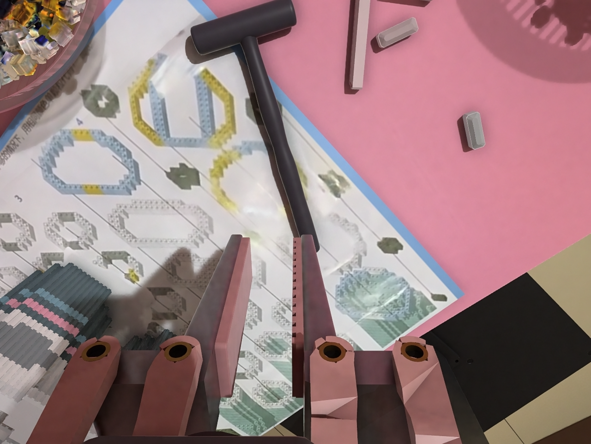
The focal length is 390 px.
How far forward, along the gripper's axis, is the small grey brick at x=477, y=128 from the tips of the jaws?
3 inches.
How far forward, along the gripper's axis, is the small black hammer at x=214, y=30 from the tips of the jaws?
3 inches.
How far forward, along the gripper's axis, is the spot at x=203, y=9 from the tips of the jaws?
4 inches.
